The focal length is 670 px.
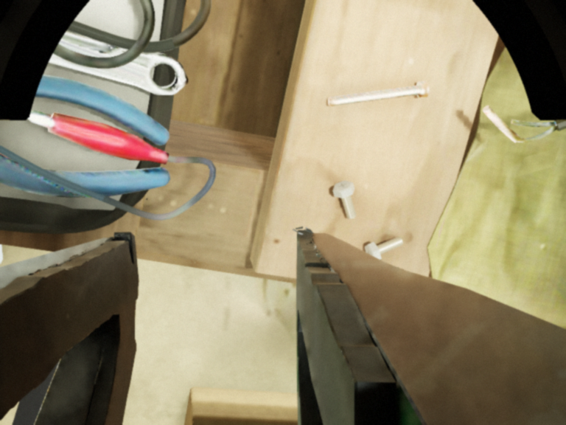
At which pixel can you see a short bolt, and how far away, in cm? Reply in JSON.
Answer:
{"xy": [346, 188], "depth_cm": 33.0}

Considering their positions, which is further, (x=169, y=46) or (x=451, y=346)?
(x=169, y=46)

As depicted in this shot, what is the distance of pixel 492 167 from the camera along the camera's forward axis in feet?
1.194

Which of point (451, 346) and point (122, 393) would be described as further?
point (122, 393)

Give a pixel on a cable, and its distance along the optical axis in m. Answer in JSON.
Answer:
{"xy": [124, 146], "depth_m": 0.280}

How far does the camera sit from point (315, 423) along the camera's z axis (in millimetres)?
87

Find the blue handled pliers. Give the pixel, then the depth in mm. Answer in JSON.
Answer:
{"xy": [149, 128], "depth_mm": 284}

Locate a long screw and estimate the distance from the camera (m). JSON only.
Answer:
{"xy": [346, 99], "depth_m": 0.321}

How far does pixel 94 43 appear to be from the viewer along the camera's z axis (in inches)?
10.83

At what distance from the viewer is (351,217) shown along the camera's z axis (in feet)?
1.118

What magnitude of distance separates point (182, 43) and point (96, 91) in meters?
0.041

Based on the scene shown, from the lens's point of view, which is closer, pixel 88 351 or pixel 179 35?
pixel 88 351

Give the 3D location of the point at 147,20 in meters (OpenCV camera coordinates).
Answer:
(-0.054, -0.076, 0.267)

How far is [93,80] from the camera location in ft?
0.953

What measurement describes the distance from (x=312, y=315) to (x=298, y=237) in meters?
0.035

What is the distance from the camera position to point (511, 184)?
14.46 inches

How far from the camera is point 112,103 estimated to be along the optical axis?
279 millimetres

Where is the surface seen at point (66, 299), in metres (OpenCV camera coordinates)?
(-0.023, 0.009, 0.072)

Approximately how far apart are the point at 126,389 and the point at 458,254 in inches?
11.82

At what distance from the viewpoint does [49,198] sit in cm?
30.4
